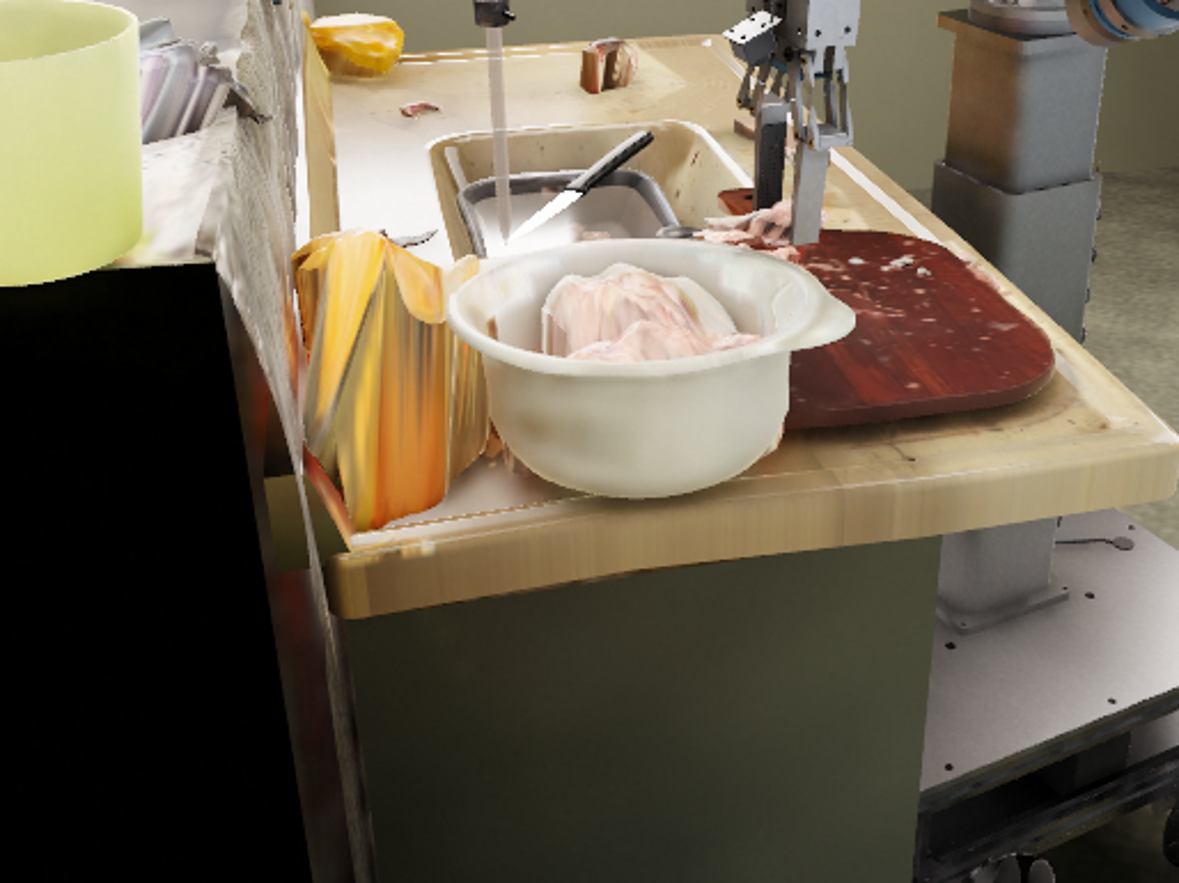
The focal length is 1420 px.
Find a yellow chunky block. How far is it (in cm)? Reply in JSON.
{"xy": [349, 49], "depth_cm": 187.3}
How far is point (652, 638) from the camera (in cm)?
110.3
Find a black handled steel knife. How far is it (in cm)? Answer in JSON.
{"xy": [597, 175], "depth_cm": 162.8}
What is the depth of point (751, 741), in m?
1.17
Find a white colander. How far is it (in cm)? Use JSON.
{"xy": [627, 450], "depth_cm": 89.9}
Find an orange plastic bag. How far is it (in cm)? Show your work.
Location: (420, 391)
Endpoints: (384, 236), (403, 515)
Apparent size = sqrt((403 - 384)^2 + (515 - 236)^2) = 280 px
True size: about 18.6 cm
Distance = focal length * true size / apparent size = 1420 * 18.6 / 280 = 94.3 cm
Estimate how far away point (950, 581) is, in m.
1.75
